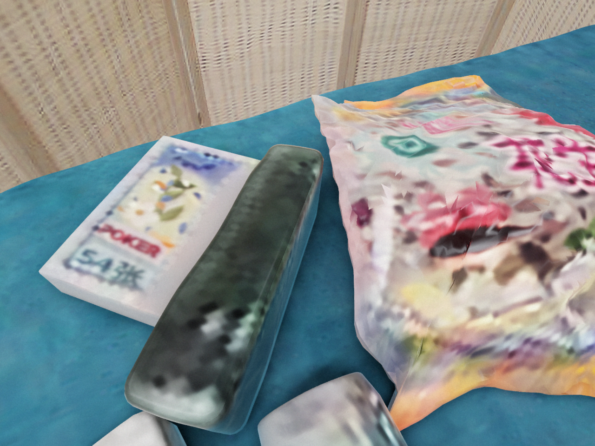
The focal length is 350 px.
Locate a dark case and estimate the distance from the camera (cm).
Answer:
[181,384], 9.1 cm

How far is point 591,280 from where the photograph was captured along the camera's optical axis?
12.2cm

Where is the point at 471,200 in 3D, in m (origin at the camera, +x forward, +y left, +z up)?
(0.125, -0.063, 0.008)

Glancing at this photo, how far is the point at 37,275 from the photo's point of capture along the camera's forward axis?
152mm

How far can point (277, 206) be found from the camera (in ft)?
0.419

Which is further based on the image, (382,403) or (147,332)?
(147,332)

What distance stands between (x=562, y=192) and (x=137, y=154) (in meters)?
0.205

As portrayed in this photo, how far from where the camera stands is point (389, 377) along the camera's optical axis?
117 mm

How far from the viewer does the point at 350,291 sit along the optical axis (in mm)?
152

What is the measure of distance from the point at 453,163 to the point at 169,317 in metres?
0.117

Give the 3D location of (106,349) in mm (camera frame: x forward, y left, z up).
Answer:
(134, 74, -49)

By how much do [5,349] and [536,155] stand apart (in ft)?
0.709

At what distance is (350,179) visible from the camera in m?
0.139

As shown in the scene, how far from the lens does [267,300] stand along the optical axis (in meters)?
0.108

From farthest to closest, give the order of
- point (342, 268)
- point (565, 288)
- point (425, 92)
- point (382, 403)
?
point (425, 92) → point (342, 268) → point (565, 288) → point (382, 403)

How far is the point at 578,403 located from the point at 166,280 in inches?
6.28

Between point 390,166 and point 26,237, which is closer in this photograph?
point 390,166

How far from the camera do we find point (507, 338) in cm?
12.3
